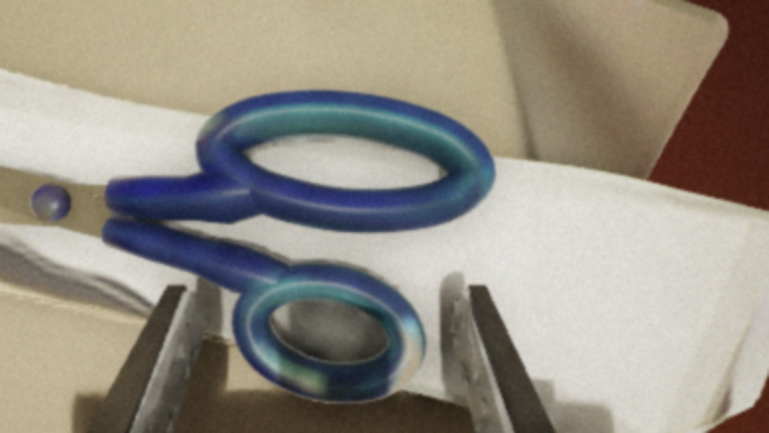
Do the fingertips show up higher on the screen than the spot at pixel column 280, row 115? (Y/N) N.
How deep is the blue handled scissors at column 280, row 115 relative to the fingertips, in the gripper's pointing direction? 3.5 cm from the fingertips.
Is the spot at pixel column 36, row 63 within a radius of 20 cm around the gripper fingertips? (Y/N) Y
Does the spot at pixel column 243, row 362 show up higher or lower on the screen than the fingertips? In the image, the spot at pixel column 243, row 362 appears lower than the fingertips.
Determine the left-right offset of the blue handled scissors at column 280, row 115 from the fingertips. 1.2 cm to the left to line up with the blue handled scissors at column 280, row 115.
